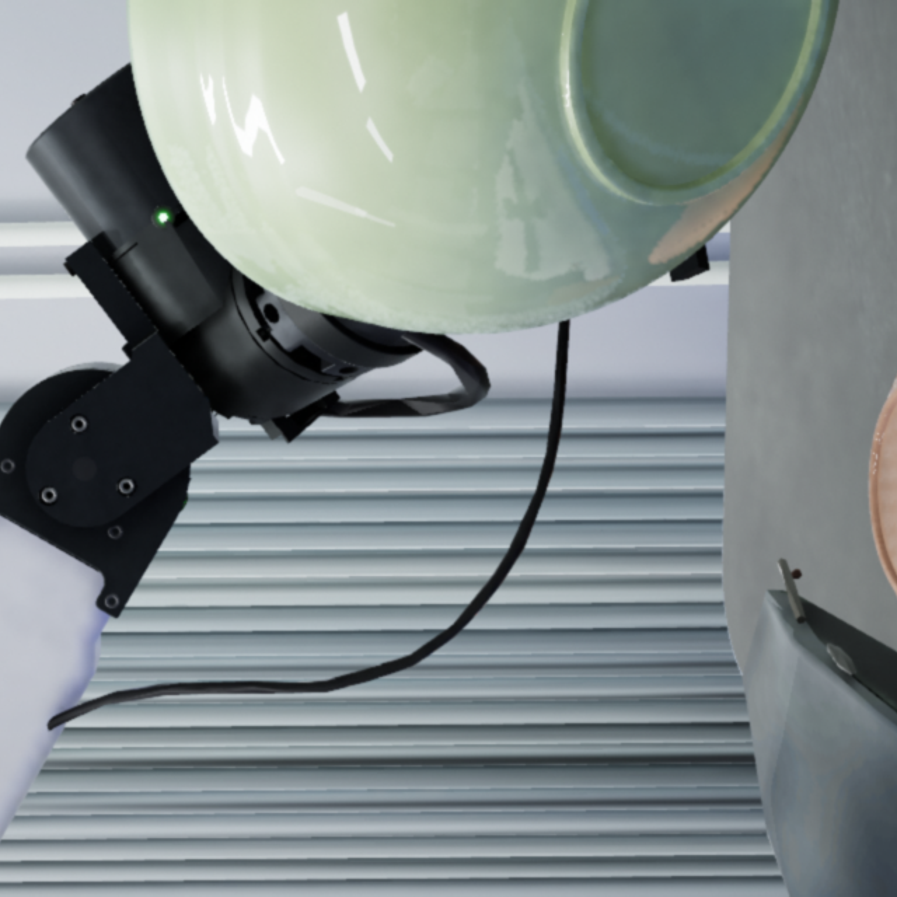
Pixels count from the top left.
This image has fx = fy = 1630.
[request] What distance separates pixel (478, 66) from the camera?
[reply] Looks like 266 mm.
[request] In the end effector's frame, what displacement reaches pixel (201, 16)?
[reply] Head 10 mm to the left, 17 mm up and 175 mm forward.
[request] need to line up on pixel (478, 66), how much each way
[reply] Go 36 mm to the right and 13 mm up.
